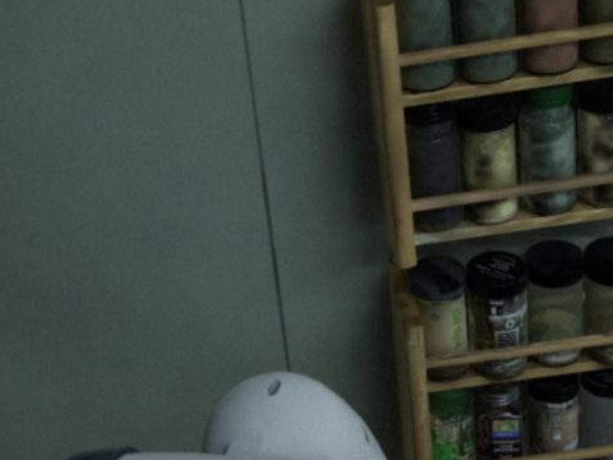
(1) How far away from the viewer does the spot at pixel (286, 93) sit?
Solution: 1.20 m
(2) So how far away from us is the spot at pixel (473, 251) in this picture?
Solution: 1.30 m
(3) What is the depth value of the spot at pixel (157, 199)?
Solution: 1.24 m
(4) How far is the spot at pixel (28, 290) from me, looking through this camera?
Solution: 1.27 m
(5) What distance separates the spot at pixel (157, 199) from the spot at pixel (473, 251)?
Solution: 0.29 m
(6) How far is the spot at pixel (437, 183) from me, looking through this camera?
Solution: 1.17 m
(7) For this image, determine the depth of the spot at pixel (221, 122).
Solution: 1.20 m
